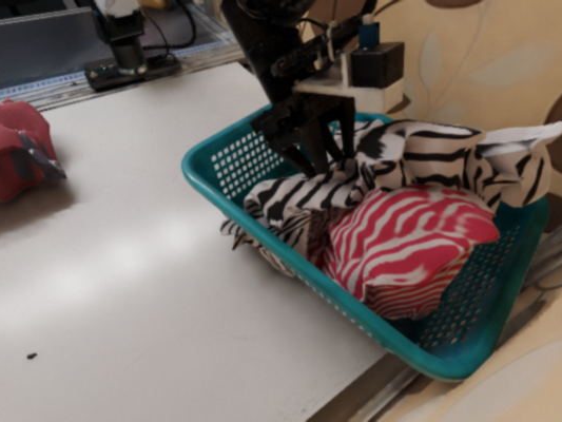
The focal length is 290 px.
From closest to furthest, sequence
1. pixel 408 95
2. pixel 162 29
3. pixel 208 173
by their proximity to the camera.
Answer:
pixel 208 173 < pixel 408 95 < pixel 162 29

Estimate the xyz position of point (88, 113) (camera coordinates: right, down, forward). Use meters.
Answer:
(-0.385, -0.195, 0.582)

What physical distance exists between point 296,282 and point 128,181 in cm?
31.5

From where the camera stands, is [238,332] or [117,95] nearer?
[238,332]

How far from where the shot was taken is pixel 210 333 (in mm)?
323

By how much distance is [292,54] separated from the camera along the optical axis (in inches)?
9.21

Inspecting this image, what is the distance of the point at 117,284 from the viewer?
35.8 centimetres

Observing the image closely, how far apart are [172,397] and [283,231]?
19.6cm

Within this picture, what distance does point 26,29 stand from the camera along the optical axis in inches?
32.68

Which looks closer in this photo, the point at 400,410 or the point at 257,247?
the point at 400,410

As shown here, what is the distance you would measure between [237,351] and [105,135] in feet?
1.52

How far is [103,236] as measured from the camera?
15.78 inches

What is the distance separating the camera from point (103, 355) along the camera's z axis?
0.31m

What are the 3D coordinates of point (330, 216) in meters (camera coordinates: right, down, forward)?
(0.061, 0.007, 0.356)

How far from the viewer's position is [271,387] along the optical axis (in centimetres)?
29.1

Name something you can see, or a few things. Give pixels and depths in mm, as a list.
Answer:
- teal plastic basket (199,166): 357 mm

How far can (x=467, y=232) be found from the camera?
0.668ft

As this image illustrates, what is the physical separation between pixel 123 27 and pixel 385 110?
0.57 metres
